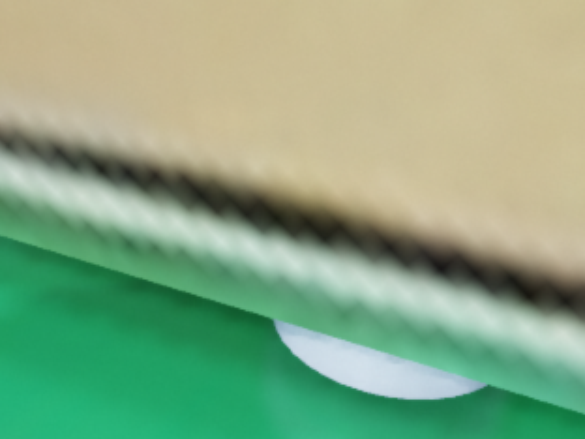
[request] Tell me the distance from the camera to the spot at column 34, row 302.
(A) 10.3 inches
(B) 5.7 inches
(C) 18.6 inches
(D) 33.5 inches
[reply] B
[request] From the viewpoint of this shot, is the spot at column 315, row 353 under 8 inches away?
(A) Yes
(B) No
[reply] A
[request] Estimate the distance that separates the spot at column 239, row 357 and the spot at column 315, row 353.
[reply] 0.6 inches
[request] Not the pixel distance, the real one: how far is the spot at column 319, row 436 from the spot at column 34, row 302?
(A) 1.7 inches
(B) 2.6 inches
[reply] B
